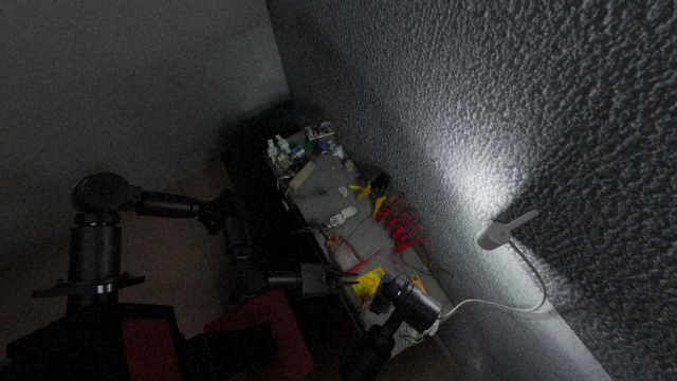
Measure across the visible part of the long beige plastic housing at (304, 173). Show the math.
Real span: about 14.1 cm
Edges: (289, 188), (314, 164)
Span in the image = sqrt((314 - 289)^2 + (188 - 164)^2) = 35 px
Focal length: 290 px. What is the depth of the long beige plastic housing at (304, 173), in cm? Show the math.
Depth = focal length * real span / span in the image = 290 * 14.1 / 35 = 116.8 cm
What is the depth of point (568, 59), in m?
0.340
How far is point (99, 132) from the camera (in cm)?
142.1
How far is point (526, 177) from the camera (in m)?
0.482
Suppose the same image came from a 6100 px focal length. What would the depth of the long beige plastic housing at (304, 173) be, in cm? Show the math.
Depth = focal length * real span / span in the image = 6100 * 14.1 / 35 = 2457.4 cm
